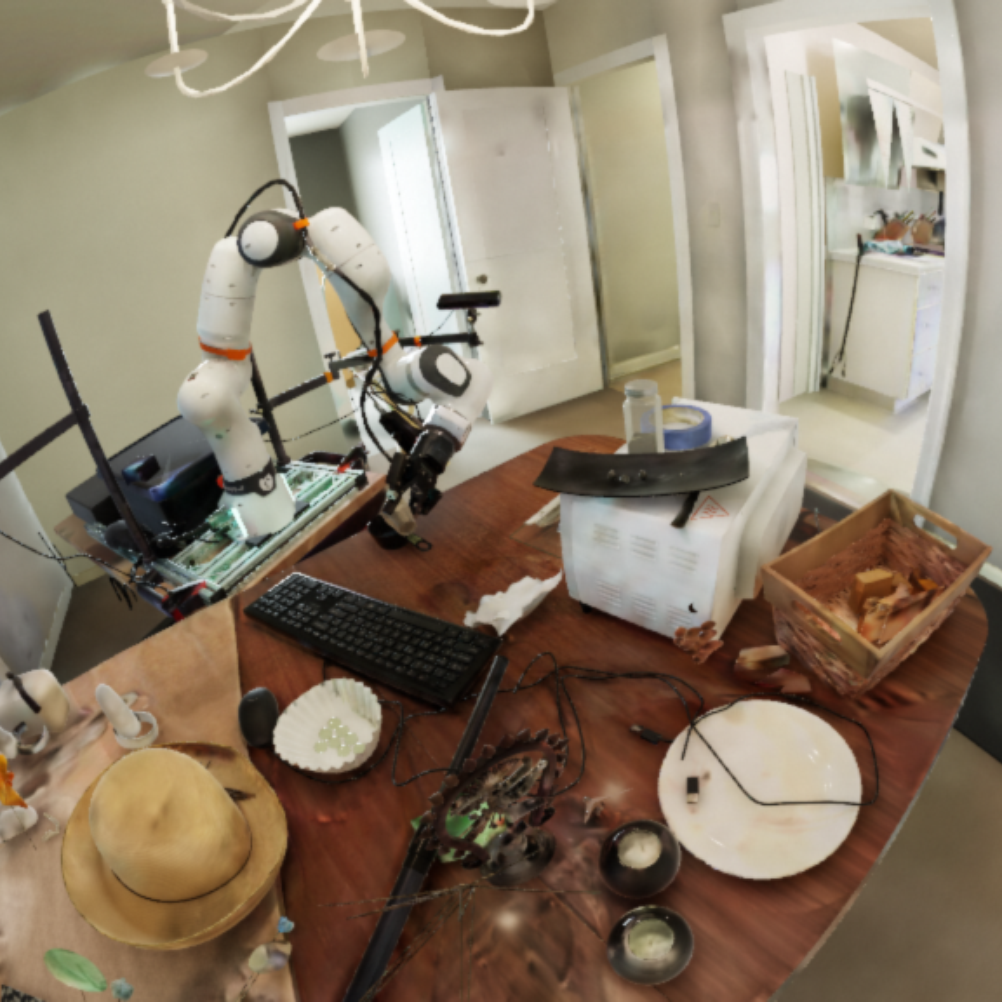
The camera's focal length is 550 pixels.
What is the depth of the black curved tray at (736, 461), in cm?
68.4
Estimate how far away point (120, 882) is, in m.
0.383
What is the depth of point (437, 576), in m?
0.918
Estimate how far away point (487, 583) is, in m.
0.885
